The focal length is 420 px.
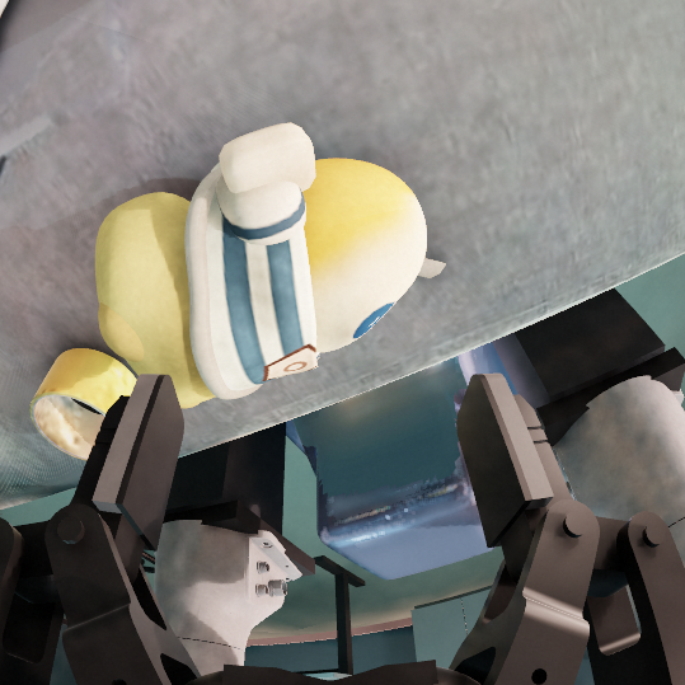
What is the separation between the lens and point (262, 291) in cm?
15.1

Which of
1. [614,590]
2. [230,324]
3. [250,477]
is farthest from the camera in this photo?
[250,477]

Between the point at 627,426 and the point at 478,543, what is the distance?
0.27 meters

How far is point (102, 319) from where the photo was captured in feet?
0.47

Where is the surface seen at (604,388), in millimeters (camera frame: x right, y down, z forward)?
(254, 43, 351)

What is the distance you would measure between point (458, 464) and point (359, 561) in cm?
18.7

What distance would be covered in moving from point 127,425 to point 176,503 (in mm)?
442

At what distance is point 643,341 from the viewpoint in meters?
0.35

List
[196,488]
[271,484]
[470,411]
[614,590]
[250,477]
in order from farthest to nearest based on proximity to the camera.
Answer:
[271,484], [250,477], [196,488], [470,411], [614,590]

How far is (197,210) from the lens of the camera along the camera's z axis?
140 mm

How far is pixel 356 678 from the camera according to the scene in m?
0.05

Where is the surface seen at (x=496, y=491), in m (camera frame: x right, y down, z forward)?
(0.034, 0.032, 0.083)

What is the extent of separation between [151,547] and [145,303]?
94 millimetres

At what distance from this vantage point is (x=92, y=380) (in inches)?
10.58

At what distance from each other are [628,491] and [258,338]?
13.04 inches

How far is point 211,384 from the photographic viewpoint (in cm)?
16.4

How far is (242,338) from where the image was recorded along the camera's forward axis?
158 millimetres

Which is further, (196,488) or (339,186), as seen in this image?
(196,488)

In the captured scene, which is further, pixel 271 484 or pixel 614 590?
pixel 271 484

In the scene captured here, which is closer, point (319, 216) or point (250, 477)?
point (319, 216)

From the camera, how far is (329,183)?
0.16m

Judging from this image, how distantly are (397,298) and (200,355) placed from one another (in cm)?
8.8

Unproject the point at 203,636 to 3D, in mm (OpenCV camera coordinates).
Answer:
(-137, 303, 341)
